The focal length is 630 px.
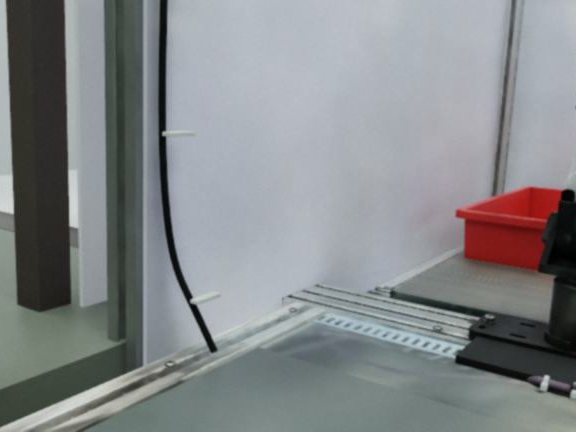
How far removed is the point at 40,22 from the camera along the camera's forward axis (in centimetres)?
60.7

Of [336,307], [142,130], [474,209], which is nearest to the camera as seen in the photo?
[142,130]

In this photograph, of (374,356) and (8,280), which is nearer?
(374,356)

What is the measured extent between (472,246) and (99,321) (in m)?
0.59

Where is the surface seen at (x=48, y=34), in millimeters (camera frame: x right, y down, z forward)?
(-237, -180, 616)

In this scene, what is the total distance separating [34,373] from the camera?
1.662 ft

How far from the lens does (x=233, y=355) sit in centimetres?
56.8

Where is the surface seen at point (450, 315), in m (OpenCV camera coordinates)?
(0.183, 0.112, 0.707)

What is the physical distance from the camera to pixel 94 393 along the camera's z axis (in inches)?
18.91

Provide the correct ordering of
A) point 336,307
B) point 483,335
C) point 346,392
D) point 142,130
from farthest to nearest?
point 336,307 → point 483,335 → point 142,130 → point 346,392

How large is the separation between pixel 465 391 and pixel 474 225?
48.6 centimetres

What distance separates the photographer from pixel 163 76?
52.2 cm

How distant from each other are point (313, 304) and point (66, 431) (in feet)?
1.14

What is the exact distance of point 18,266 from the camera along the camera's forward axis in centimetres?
66.0

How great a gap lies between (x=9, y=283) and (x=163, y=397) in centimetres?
36.1

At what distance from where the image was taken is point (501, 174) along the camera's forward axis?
136.7cm

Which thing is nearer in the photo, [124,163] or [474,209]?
[124,163]

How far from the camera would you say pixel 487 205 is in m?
1.06

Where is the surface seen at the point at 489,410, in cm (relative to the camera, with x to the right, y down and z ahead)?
(15.5, 14.9, 48.3)

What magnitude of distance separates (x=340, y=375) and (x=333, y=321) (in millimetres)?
142

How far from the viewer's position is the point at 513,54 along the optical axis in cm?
132.4

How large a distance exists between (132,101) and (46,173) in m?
0.17

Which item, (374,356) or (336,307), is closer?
(374,356)
